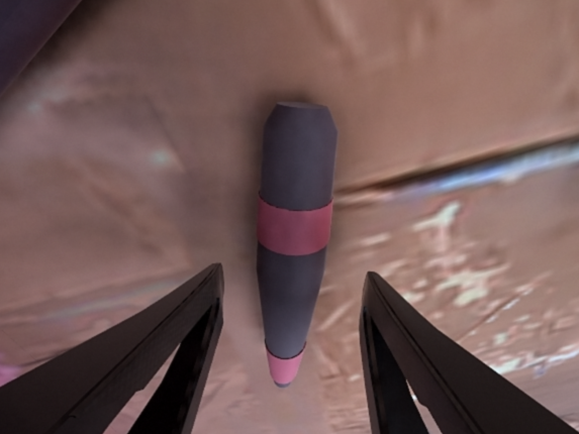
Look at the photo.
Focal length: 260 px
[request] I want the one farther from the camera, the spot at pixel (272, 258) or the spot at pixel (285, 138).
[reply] the spot at pixel (272, 258)
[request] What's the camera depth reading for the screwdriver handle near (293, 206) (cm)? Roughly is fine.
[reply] around 8 cm
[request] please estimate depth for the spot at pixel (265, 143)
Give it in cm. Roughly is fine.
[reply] around 8 cm
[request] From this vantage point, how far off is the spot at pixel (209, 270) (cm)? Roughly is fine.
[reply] around 9 cm
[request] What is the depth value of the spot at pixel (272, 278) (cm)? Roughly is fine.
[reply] around 10 cm
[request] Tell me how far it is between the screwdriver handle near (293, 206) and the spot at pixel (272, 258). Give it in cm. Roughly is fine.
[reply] around 2 cm
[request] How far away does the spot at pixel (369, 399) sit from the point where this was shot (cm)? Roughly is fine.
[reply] around 8 cm
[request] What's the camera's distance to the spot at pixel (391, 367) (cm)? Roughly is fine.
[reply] around 8 cm
